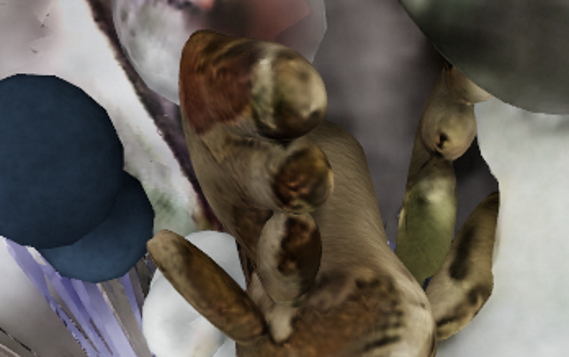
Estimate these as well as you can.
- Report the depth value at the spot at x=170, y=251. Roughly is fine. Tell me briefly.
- It's about 19 cm away.
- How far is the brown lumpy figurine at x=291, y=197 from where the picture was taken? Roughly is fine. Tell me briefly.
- Estimated at 17 cm.
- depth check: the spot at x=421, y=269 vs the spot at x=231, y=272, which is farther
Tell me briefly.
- The spot at x=231, y=272 is further.
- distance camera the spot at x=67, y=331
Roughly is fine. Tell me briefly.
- I'd say 28 cm.
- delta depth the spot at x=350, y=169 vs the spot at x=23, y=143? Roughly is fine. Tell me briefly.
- About 4 cm.
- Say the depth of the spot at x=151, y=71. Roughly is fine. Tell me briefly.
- The camera is 20 cm from the spot at x=151, y=71.
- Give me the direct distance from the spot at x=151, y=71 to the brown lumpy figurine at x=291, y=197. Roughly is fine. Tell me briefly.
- Approximately 5 cm.
